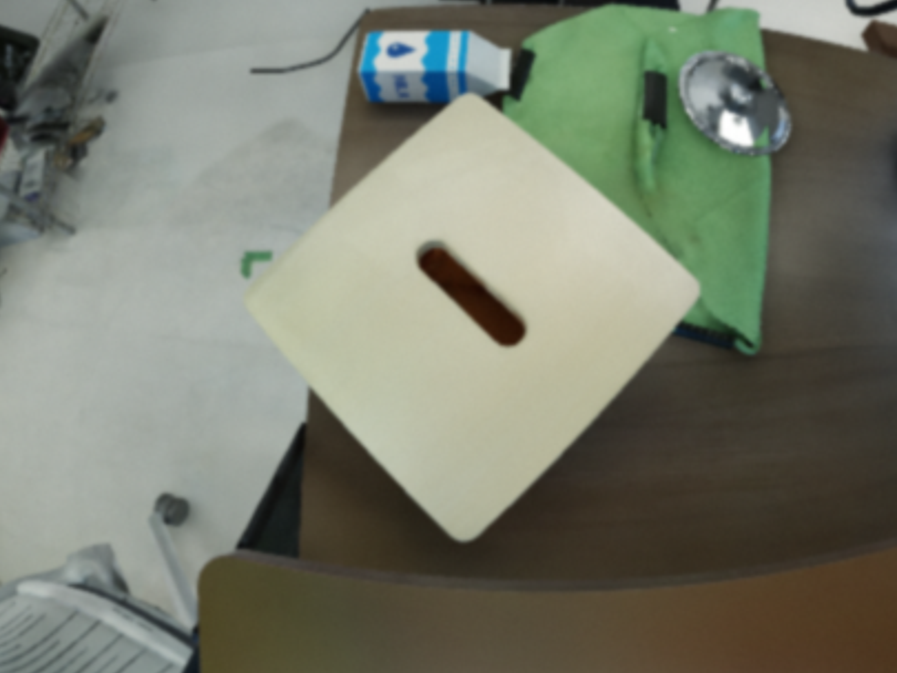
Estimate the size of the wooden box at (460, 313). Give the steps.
Real size ≈ 15.0 cm
Edge pixels: (347, 427), (590, 184)
Size in the image = √((590 - 347)² + (427 - 184)²) = 344 px
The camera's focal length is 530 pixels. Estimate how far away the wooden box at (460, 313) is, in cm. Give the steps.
Distance from the camera = focal length · real size / size in the image = 530 · 15.0 / 344 = 23.1 cm
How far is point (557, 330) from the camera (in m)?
0.216
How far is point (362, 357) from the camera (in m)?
0.219
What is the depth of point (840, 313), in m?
0.311
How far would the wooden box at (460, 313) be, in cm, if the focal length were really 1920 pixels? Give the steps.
Distance from the camera = focal length · real size / size in the image = 1920 · 15.0 / 344 = 83.7 cm
